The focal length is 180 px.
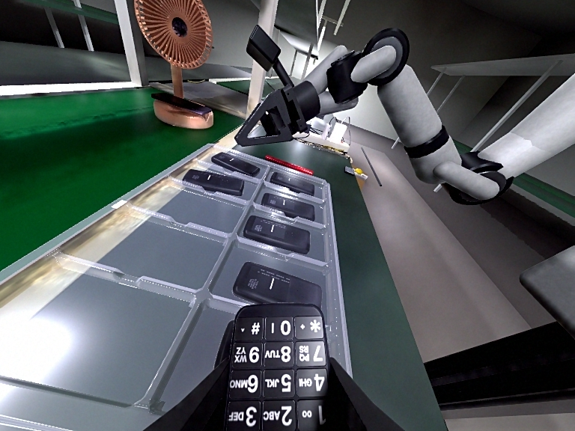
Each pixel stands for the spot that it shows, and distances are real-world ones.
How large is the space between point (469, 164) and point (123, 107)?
851 mm

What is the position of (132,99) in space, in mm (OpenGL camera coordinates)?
(-499, 376, -585)

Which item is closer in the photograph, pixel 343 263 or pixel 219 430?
pixel 219 430

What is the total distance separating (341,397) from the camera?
0.224 ft

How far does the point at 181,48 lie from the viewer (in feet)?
1.564

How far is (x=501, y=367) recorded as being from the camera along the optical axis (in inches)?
15.17

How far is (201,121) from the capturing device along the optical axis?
545 millimetres

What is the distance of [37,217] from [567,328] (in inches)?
28.51

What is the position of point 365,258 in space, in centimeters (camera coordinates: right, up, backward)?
(14.1, -7.7, -32.6)

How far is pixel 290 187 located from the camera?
41.6 centimetres

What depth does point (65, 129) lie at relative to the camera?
0.368 m

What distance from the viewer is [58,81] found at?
0.513 metres

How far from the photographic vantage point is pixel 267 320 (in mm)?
89

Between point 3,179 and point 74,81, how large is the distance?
52.5 centimetres

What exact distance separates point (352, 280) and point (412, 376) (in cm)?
11.9

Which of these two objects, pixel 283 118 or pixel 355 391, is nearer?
pixel 355 391

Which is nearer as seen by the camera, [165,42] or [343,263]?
[343,263]
